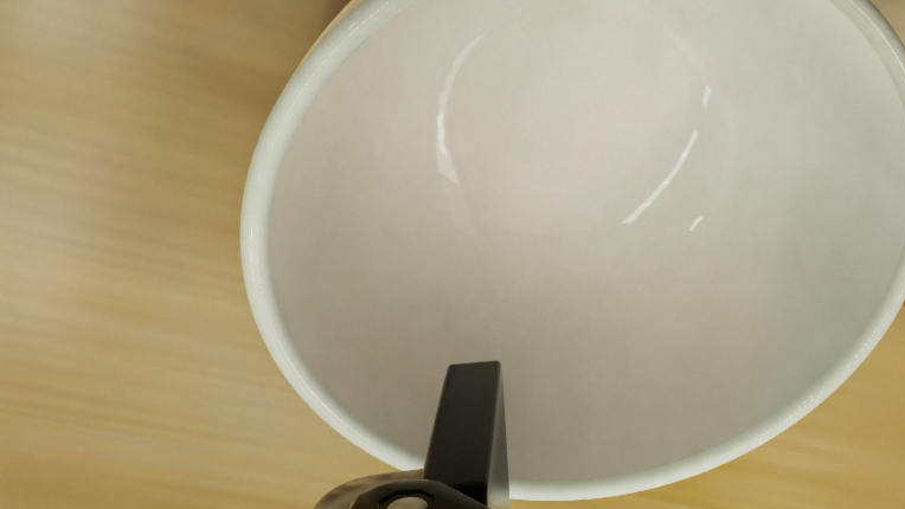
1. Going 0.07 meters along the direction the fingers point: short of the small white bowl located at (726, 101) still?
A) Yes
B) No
A
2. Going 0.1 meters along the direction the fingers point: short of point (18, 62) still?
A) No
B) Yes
A
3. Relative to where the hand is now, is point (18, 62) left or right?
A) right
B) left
B
